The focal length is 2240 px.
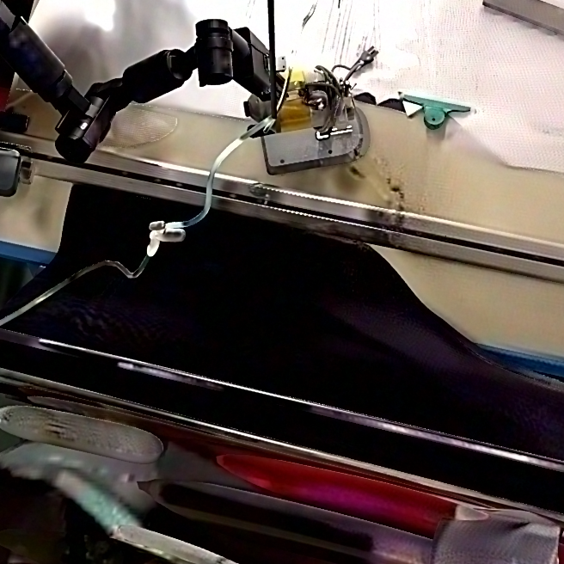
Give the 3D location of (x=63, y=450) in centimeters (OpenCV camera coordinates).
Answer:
(-41.1, 31.6, 421.7)

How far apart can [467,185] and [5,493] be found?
111.8cm

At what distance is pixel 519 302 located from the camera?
446.5cm

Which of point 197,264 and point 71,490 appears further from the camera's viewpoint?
point 197,264

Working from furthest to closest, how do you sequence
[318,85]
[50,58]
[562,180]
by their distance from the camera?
[562,180]
[318,85]
[50,58]

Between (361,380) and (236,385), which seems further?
(361,380)

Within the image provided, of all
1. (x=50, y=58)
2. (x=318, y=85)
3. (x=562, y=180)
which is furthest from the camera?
(x=562, y=180)

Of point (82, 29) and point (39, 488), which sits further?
point (82, 29)

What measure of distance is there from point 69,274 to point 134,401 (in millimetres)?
290

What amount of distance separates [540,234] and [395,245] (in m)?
0.29

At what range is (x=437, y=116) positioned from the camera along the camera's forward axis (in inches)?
178.39

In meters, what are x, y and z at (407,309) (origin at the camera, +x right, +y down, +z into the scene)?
(0.249, 0.054, 4.455)

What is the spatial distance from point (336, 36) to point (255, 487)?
39.04 inches

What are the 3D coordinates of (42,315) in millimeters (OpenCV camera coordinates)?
(-471, 67, 4424)

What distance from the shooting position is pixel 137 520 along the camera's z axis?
4146 mm

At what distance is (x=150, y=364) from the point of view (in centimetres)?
404.7

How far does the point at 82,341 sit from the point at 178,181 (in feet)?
1.25

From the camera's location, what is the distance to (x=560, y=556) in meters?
4.10

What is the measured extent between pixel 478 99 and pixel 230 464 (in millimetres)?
945

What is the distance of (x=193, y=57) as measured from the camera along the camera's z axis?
388.5 cm

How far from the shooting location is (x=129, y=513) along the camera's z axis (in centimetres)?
415.2

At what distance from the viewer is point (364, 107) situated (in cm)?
456.9

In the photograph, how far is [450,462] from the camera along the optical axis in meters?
4.35
